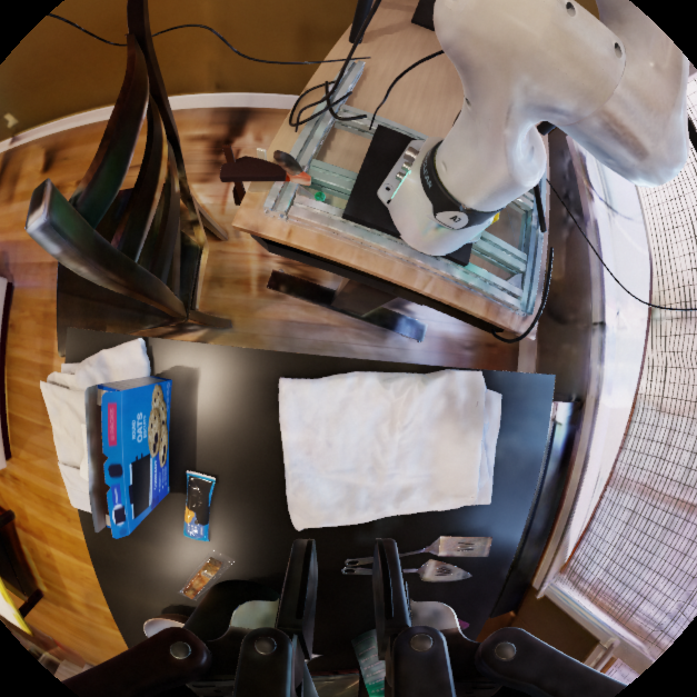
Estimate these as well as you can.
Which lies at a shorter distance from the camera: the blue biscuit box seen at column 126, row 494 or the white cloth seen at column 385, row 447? The blue biscuit box
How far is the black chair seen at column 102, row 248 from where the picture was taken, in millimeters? 257 mm
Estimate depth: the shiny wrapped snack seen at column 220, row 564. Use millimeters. 413 mm
